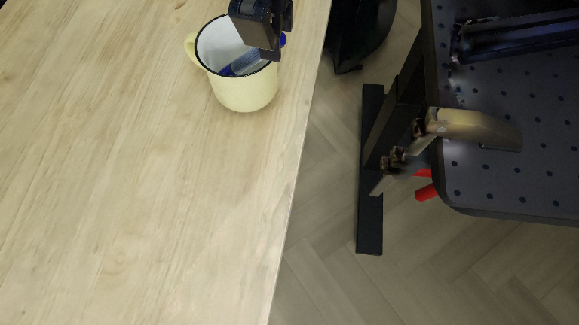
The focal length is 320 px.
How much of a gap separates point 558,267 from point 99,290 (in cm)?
122.6

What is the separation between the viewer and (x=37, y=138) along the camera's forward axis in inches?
16.32

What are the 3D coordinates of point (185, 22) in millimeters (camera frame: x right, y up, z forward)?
(-161, 217, 491)

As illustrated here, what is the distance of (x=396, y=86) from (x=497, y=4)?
0.306m

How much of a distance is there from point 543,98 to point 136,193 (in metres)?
0.470

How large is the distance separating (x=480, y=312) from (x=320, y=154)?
2.241ft

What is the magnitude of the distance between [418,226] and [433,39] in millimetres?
794

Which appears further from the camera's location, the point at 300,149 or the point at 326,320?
the point at 326,320

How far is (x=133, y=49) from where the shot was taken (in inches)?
18.55

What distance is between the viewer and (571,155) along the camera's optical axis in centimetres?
31.4

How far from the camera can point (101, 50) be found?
1.544 feet

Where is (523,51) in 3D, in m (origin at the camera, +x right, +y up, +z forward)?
(0.262, 0.125, 0.357)

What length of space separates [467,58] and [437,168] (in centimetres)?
12.7

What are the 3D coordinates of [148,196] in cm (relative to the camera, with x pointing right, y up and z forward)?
(-16.8, -4.1, 38.2)

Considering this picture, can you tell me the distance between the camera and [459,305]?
944 mm

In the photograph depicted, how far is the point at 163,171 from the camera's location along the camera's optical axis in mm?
394

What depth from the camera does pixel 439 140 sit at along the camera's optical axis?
1.070ft

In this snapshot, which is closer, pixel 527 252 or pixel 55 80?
pixel 55 80

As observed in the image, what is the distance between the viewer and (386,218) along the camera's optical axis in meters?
1.051

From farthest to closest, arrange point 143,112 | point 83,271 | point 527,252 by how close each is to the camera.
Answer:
point 527,252
point 143,112
point 83,271

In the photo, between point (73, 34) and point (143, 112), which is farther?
point (73, 34)

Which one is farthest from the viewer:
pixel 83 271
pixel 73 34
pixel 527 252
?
pixel 527 252

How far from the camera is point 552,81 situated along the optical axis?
0.349m
